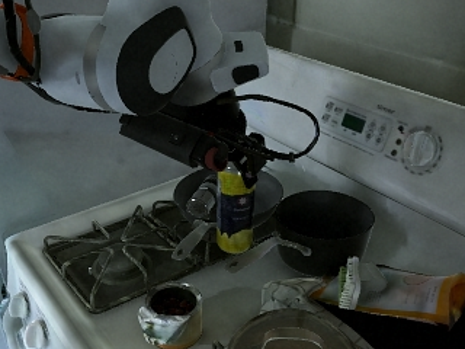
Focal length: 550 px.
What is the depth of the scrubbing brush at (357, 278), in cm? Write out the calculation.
Physical size ≈ 6.6 cm
Edge pixels: (338, 291), (376, 266)
Size in the image = √((376 - 338)² + (291 - 266)²) = 45 px
Depth = focal length × physical size / size in the image = 550 × 6.6 / 45 = 80.7 cm
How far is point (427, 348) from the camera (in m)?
0.73
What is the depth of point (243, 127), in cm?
68.4
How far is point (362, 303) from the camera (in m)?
0.78
